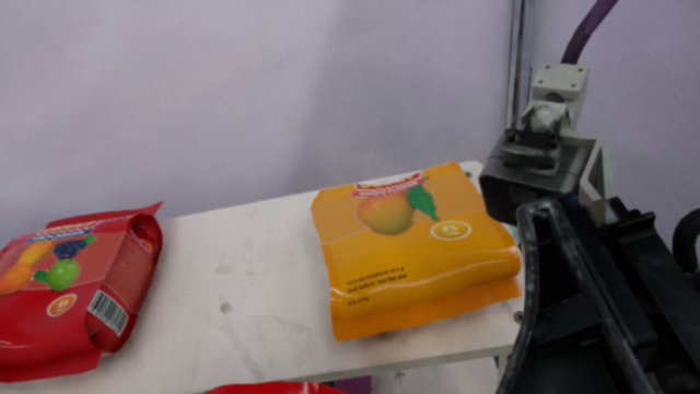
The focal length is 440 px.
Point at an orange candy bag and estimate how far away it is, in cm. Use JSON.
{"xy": [434, 236], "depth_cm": 31.9}
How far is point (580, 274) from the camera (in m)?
0.122
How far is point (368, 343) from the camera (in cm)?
33.8
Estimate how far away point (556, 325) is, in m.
0.122
